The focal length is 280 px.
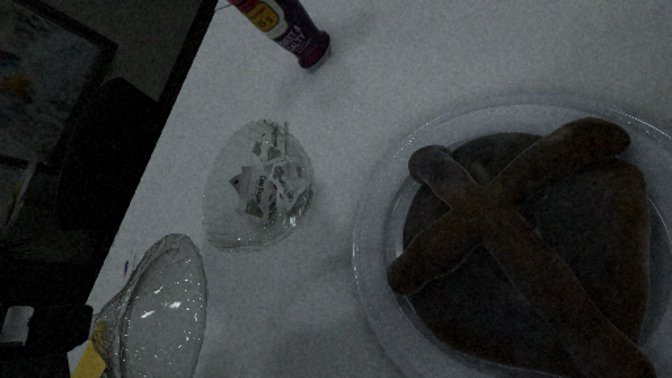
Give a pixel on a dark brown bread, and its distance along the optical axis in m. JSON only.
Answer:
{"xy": [555, 259], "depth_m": 0.118}

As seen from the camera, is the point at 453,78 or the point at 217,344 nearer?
the point at 453,78

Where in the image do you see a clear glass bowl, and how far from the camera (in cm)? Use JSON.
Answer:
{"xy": [271, 141], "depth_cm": 28.5}

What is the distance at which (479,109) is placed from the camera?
0.185 metres

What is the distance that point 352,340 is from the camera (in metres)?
0.205

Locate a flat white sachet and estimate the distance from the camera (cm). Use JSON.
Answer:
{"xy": [253, 208], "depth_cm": 29.1}

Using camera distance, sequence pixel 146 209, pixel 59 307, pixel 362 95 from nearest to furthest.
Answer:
pixel 59 307 < pixel 362 95 < pixel 146 209

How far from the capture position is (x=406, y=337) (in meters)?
0.174

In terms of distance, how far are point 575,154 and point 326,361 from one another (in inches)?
8.17

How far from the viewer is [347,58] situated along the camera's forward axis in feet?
0.974

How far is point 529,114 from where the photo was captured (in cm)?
16.8

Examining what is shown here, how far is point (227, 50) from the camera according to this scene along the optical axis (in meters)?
0.493

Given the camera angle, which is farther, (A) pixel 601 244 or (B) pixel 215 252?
(B) pixel 215 252

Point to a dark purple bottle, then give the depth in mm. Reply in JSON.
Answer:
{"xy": [280, 16], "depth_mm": 265}

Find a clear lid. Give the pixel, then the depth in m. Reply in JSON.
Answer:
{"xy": [143, 311], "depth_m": 0.177}

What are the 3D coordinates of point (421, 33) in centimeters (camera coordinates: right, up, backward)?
(7.7, 13.8, -24.7)

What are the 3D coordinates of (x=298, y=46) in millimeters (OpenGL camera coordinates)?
(-40, 153, -298)

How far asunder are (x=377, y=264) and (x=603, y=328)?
0.389 feet

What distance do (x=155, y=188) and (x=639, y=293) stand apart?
608mm

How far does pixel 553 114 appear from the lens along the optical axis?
16.0 cm

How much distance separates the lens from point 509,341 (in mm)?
129

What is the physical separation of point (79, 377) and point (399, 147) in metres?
0.622
